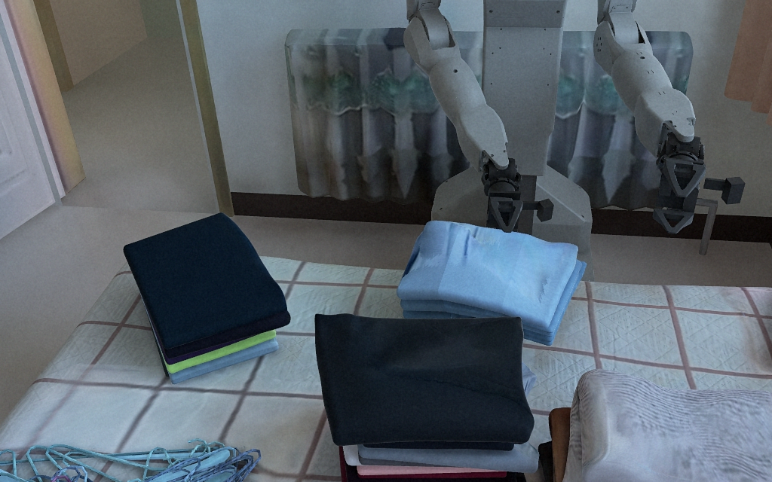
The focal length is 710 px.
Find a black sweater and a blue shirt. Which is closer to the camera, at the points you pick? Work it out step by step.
Black sweater: pixel (478, 360), depth ~ 106.7 cm
Blue shirt: pixel (229, 360), depth ~ 138.8 cm
Comparison: 106.7 < 138.8
Closer to the camera: black sweater
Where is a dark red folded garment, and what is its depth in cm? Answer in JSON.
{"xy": [469, 474], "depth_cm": 105.1}
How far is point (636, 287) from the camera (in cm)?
156.7
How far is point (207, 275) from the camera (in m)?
1.408
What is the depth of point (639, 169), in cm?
240.3
